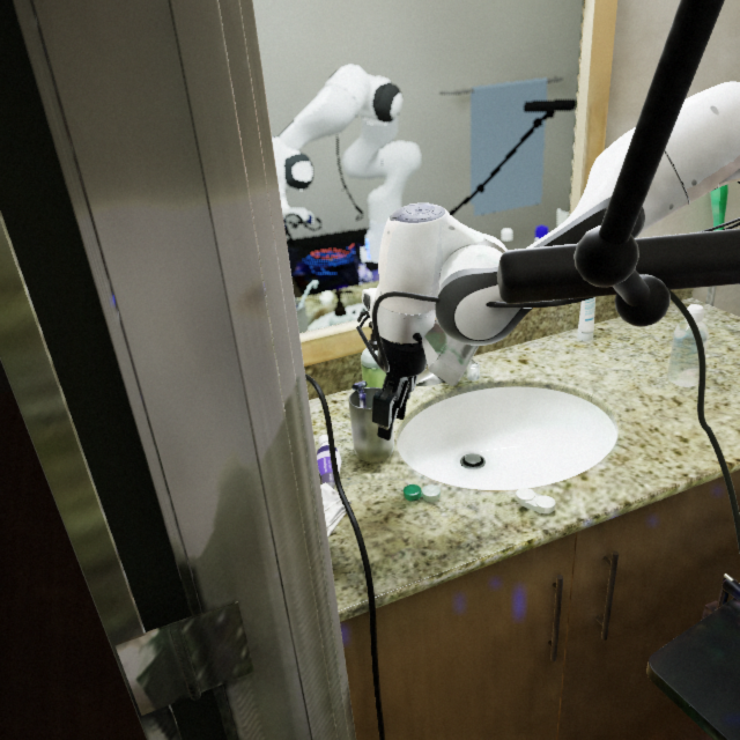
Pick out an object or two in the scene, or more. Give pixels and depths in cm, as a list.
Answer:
- black power cord (380, 722): 94.5 cm

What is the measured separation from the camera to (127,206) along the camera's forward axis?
510 mm

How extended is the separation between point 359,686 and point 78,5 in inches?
35.80

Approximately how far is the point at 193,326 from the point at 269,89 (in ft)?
2.232

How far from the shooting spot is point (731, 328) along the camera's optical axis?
1499 millimetres

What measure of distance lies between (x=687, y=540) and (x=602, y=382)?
0.343 m

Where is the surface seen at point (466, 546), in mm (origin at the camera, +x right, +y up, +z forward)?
(141, -258, 947)

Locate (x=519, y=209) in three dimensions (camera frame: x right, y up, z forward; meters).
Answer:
(0.319, 0.341, 1.380)

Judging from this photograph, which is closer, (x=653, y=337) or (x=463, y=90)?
(x=463, y=90)

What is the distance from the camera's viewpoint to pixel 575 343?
4.897 feet

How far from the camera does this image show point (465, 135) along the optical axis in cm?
126.3

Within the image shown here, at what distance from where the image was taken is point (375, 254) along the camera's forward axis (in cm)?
129.4

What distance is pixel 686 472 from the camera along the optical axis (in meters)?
1.057

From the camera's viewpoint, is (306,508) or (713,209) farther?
(713,209)

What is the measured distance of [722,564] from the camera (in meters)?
1.228

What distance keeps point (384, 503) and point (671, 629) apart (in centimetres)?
66.4

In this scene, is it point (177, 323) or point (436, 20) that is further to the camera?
point (436, 20)

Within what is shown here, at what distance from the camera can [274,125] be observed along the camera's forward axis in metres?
1.120
